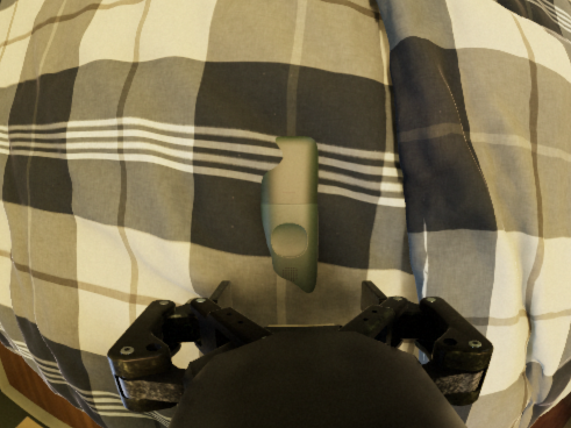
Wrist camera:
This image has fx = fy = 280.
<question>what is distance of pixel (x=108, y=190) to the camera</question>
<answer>Approximately 21.9 cm</answer>
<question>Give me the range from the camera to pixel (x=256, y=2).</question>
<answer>Approximately 19.3 cm</answer>
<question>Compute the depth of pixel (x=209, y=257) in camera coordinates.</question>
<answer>Approximately 20.8 cm</answer>
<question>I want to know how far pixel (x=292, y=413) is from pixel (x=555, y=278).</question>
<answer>Approximately 28.0 cm</answer>
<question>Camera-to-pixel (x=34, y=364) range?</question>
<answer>Approximately 25.9 cm</answer>
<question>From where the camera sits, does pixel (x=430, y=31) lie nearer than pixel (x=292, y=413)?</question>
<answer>No</answer>
